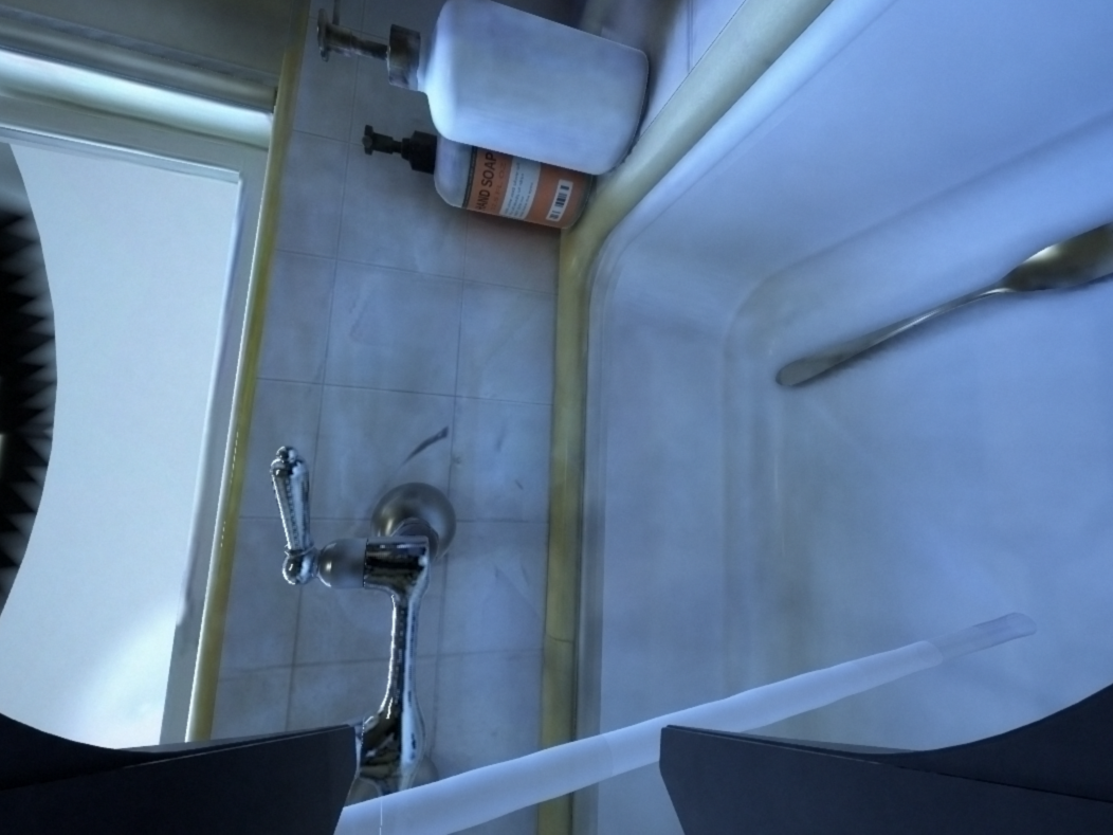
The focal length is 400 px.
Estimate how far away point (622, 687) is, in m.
0.324
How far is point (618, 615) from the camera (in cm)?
33.1
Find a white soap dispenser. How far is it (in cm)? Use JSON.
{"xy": [498, 87], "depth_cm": 23.8}
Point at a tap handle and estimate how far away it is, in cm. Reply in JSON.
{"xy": [298, 570], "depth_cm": 21.7}
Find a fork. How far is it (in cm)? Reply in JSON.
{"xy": [1057, 272], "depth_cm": 19.0}
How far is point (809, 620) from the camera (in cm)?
29.7
